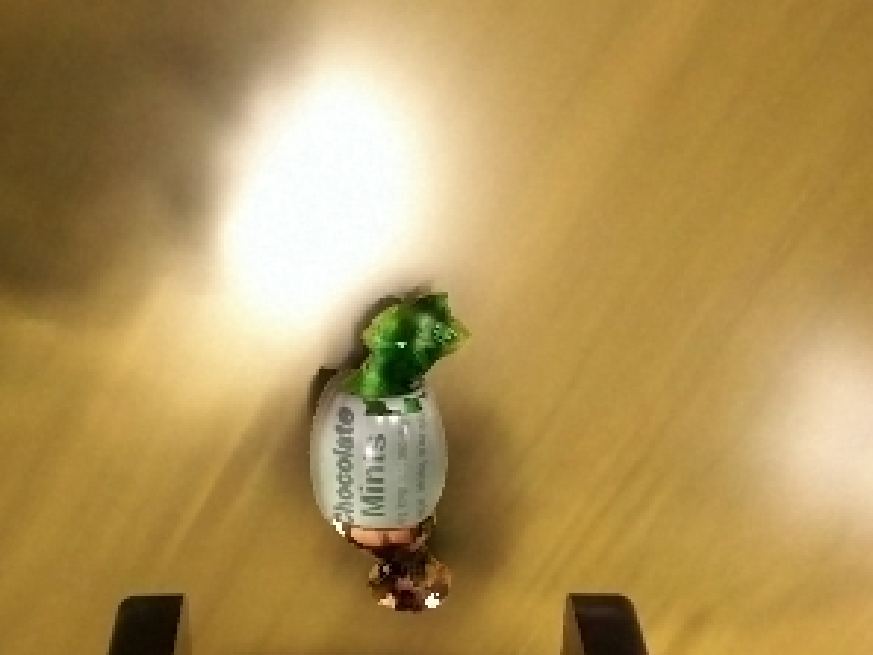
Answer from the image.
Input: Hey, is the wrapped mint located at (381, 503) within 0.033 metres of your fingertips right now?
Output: no
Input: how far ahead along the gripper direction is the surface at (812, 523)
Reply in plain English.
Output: To be level with the surface at (812, 523), the gripper must still advance 0.07 metres.
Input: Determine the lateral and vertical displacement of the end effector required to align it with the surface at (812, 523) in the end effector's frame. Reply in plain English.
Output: To line the gripper up with the surface at (812, 523) in its own frame, it should move 0.08 metres to the right and 0.03 metres down.
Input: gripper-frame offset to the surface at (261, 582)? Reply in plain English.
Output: The TCP reaches the surface at (261, 582) after a tool-frame translation of 0.02 metres to the left, 0.04 metres down and 0.07 metres forward.
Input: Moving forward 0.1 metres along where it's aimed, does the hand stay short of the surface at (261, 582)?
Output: no
